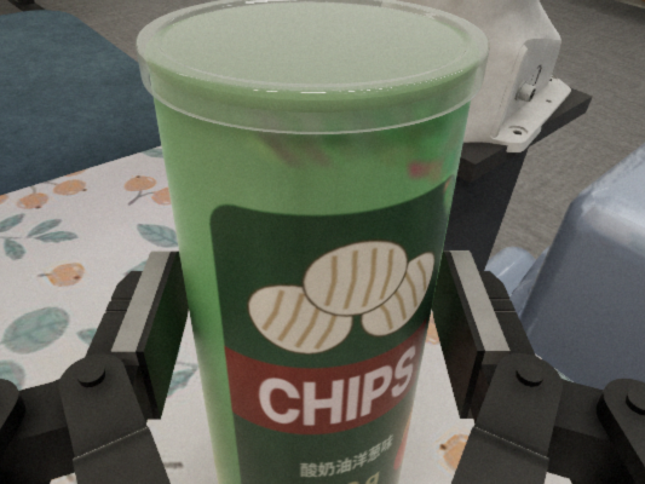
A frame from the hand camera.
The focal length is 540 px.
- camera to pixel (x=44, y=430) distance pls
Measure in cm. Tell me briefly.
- Close to 9.8 cm.
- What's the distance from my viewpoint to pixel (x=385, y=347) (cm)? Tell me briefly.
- I'd estimate 12.3 cm.
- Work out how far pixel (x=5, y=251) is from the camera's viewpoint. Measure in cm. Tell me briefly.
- Close to 34.8 cm.
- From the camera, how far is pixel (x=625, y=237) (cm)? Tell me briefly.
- Looks like 41.5 cm.
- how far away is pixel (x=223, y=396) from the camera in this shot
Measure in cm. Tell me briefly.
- 13.8 cm from the camera.
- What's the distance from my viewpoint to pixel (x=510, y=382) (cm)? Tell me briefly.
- It's roughly 10.2 cm from the lens.
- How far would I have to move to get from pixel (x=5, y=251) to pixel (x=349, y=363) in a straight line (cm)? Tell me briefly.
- My estimate is 31.3 cm.
